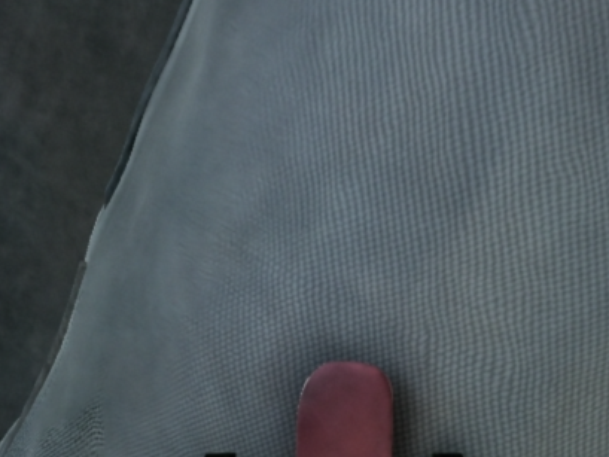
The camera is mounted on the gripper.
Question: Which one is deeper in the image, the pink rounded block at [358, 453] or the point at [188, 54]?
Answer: the point at [188, 54]

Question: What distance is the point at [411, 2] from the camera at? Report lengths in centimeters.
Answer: ~15.9cm

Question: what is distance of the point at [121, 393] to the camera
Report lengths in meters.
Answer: ~0.202m

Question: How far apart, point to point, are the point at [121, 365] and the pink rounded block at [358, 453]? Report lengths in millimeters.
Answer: ~72mm

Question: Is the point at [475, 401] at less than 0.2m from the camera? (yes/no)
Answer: yes

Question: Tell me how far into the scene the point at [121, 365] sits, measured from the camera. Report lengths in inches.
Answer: ~8.0in

